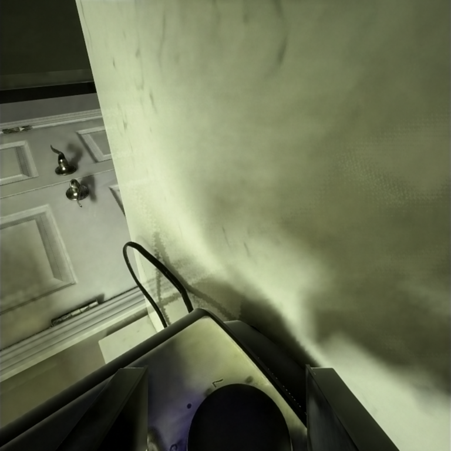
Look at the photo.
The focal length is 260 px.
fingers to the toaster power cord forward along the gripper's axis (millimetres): 157
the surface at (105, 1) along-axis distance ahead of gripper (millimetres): 67
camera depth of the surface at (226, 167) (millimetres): 104
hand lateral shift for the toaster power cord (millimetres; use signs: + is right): -42
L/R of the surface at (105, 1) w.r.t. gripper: left
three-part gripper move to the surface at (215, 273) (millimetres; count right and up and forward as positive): [-6, 23, 83]
